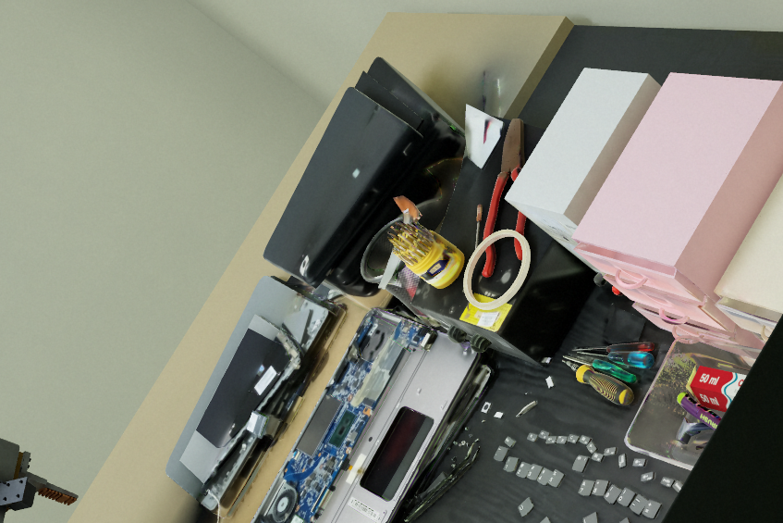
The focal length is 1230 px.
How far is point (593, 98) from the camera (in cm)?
114.6
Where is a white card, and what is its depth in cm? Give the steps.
Position in the image: (485, 129)
Opposite edges: (467, 154), (487, 114)
Apparent size = sqrt((487 - 467)^2 + (154 - 114)^2) = 45 px
Actual size: about 5.4 cm
Depth = focal length * actual size / apparent size = 1230 * 5.4 / 45 = 147.6 cm
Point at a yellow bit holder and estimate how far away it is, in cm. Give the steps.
Position in the image: (434, 264)
Opposite edges: (416, 274), (442, 237)
Apparent size = sqrt((442 - 416)^2 + (274 - 237)^2) = 45 px
Actual size: about 4.9 cm
Depth = focal length * actual size / apparent size = 1230 * 4.9 / 45 = 133.9 cm
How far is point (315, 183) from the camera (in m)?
1.537
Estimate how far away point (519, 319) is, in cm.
122.2
